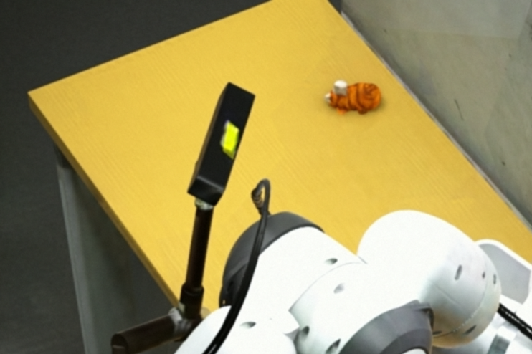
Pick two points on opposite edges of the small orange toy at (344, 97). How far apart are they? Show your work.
Actual size ≈ 7.5 cm
Edges: (324, 95), (379, 101)
Size in pixels = sqrt((379 - 324)^2 + (101 - 95)^2) = 55 px
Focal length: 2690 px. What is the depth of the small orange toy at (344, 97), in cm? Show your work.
Distance = focal length * actual size / size in pixels = 2690 * 7.5 / 55 = 366.8 cm
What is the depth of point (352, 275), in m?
2.437
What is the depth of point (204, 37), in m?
3.791
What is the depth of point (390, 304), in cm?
242.6
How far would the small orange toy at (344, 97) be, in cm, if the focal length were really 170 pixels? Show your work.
Distance = focal length * actual size / size in pixels = 170 * 7.5 / 55 = 23.2 cm
